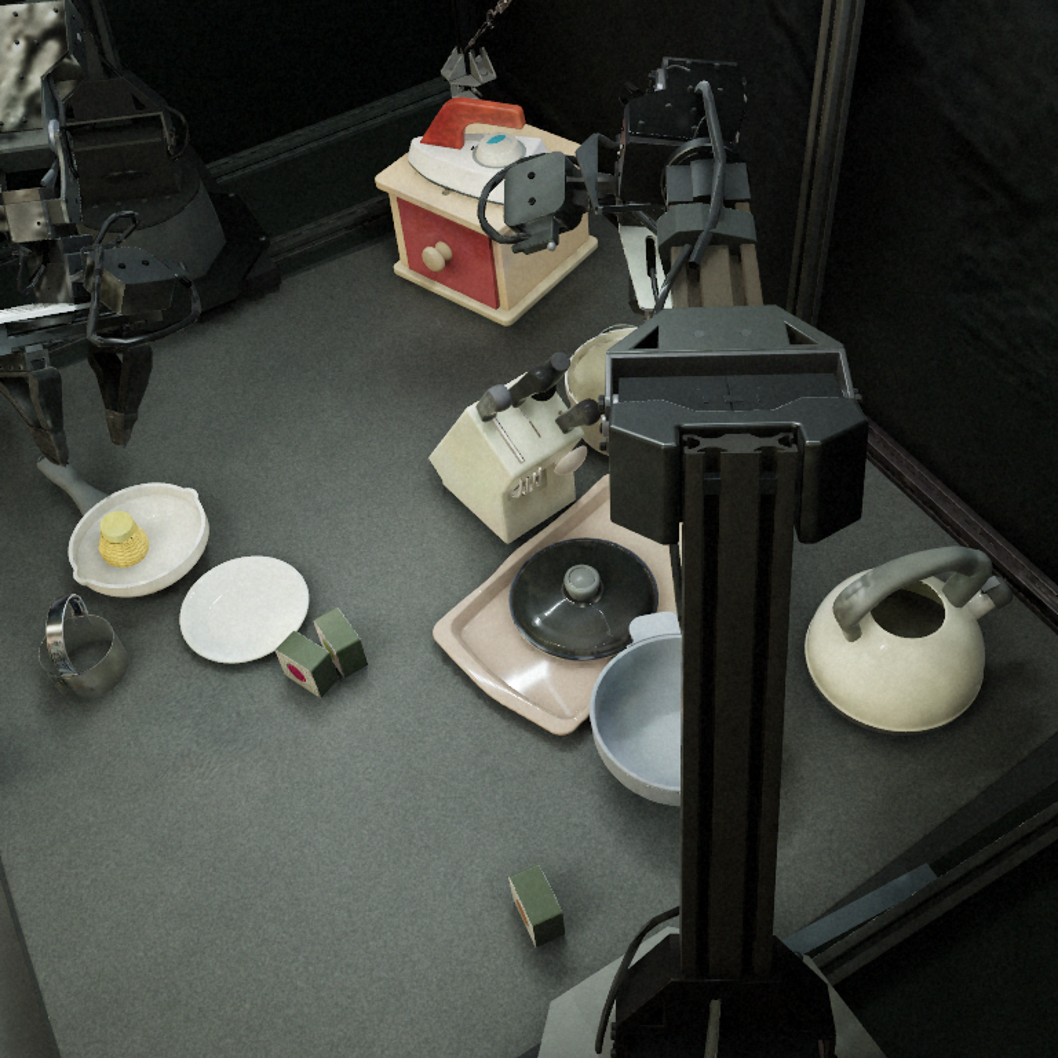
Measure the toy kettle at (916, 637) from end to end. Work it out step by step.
Physical span ≈ 11.7 cm
Opposite edges: (821, 603), (984, 661)
Span in pixels = sqrt((984 - 821)^2 + (661 - 603)^2) = 173 px
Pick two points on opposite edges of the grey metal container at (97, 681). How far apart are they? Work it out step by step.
Physical span ≈ 5.8 cm
Opposite edges: (45, 670), (110, 624)
Span in pixels = sqrt((110 - 45)^2 + (670 - 624)^2) = 80 px
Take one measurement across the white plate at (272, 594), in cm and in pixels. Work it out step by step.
Physical span ≈ 10.2 cm
Opposite edges: (180, 609), (307, 609)
Span in pixels = 307 - 180 = 127 px
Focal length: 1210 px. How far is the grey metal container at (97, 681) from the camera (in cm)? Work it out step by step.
Distance = focal length * physical span / span in pixels = 1210 * 5.8 / 80 = 87.7 cm
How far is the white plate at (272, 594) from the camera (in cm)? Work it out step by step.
Distance = focal length * physical span / span in pixels = 1210 * 10.2 / 127 = 97.2 cm
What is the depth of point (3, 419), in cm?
112.1
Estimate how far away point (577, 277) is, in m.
1.192
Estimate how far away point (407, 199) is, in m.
1.115
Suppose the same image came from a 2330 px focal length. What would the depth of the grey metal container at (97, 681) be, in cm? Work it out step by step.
Distance = focal length * physical span / span in pixels = 2330 * 5.8 / 80 = 168.9 cm
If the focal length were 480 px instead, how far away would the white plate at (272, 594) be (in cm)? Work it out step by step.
Distance = focal length * physical span / span in pixels = 480 * 10.2 / 127 = 38.6 cm
